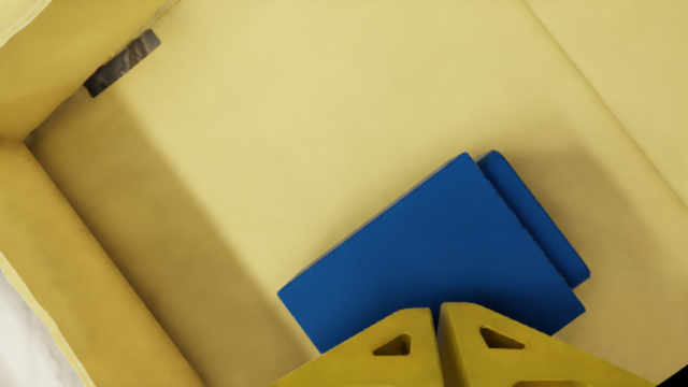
The depth at the spot at column 502, row 319 is 4 inches.
The depth at the spot at column 192, row 192 is 6 inches.
The depth at the spot at column 681, row 314 is 6 inches.
The depth at the spot at column 201, row 116 is 6 inches.
The depth at the spot at column 18, row 108 is 6 inches.
The depth at the spot at column 364, row 190 is 6 inches.
